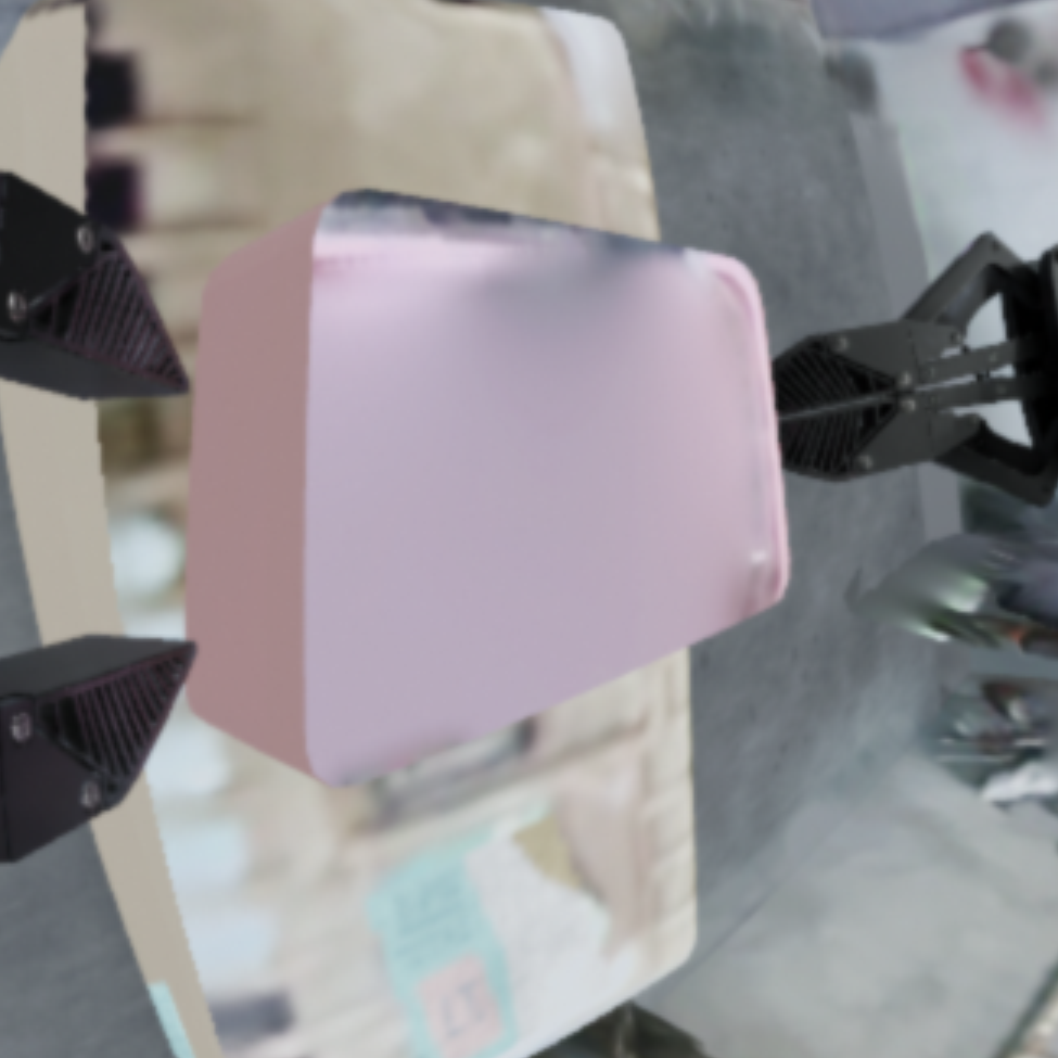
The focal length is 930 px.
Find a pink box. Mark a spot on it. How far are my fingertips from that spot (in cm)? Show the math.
Where the fingertips would meet: pixel (143, 516), depth ~ 19.4 cm
Pink box: pixel (229, 333), depth ~ 20.7 cm
Forward = object depth - fingertip depth = 20.7 - 19.4 = 1.3 cm
Right of the fingertips ~ 1.5 cm
Down from the fingertips ~ -4.2 cm
Distance = sqrt(forward**2 + right**2 + down**2) = sqrt(1.3**2 + 1.5**2 + (-4.2)**2) = 4.6 cm
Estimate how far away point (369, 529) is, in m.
0.19
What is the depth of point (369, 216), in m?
0.18
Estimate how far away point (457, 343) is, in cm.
19.9
